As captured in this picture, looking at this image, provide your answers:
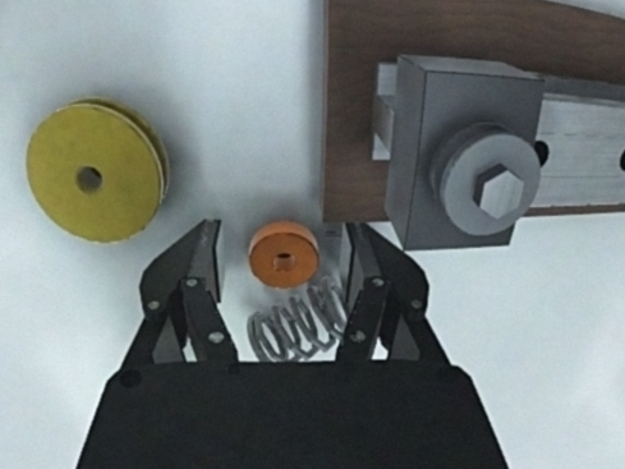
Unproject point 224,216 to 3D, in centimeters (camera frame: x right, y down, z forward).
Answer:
(-3.5, -0.7, 16.8)

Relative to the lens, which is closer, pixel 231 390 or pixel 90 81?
pixel 231 390

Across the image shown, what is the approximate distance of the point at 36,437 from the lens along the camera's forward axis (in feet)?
0.863

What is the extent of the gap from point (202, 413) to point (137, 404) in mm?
14

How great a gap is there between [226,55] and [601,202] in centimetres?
13.3

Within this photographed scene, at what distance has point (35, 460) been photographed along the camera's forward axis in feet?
0.940

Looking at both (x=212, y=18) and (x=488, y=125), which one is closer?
(x=488, y=125)

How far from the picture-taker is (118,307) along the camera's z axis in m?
0.191

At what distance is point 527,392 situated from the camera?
25.9 centimetres

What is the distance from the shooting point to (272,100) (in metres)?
0.145

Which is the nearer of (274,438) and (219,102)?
(274,438)

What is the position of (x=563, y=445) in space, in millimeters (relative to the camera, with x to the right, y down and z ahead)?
(235, 200, 323)

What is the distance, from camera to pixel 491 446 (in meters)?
0.072

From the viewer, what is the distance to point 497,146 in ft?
0.265

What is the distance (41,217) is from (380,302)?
14.5cm

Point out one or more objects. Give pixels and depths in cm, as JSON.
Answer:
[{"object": "wheel", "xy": [284, 274], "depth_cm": 17.3}, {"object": "sheave", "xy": [74, 129], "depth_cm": 12.9}, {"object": "spring", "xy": [332, 312], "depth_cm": 16.4}]

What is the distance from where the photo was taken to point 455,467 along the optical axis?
0.069 meters

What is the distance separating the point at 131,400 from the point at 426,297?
0.091m
